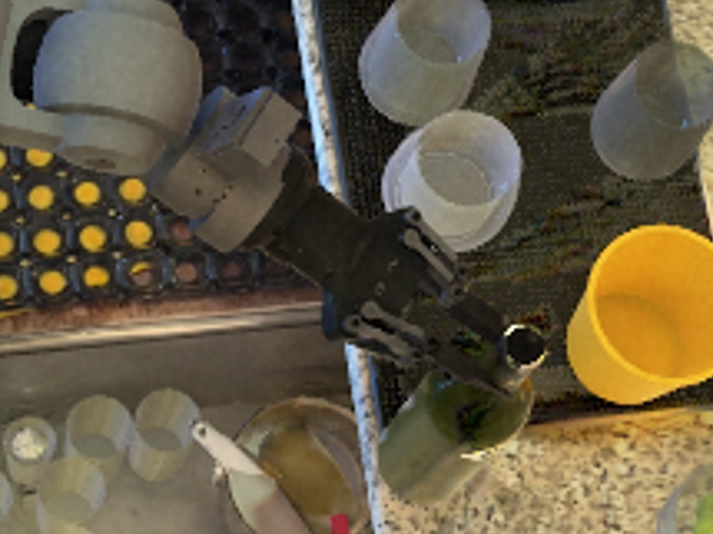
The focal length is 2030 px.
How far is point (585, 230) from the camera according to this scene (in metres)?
1.61

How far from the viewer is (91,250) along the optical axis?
5.895ft

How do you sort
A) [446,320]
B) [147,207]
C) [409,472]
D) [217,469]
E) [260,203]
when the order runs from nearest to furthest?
[260,203] → [409,472] → [446,320] → [147,207] → [217,469]

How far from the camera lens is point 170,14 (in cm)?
115.9

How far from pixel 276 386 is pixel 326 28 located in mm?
583

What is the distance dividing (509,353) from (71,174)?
0.73m

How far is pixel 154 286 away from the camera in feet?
5.93

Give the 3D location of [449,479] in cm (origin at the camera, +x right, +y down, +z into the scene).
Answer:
(6.3, 14.5, 138.5)

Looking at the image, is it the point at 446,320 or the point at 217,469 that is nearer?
the point at 446,320

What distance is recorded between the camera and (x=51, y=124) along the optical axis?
1.14m

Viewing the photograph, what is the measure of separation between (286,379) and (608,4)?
59.8 cm

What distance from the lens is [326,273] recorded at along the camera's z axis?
3.932 feet

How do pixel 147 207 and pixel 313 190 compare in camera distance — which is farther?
pixel 147 207

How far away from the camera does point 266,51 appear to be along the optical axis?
6.183 feet

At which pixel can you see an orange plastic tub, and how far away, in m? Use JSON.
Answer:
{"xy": [625, 323], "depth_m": 1.575}

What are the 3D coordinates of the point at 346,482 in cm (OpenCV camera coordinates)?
(-1.0, 21.9, 206.1)

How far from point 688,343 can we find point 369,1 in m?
0.38

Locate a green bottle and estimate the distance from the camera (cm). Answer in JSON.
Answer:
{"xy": [465, 416], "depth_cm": 127.1}

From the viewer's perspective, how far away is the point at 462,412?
1.27m
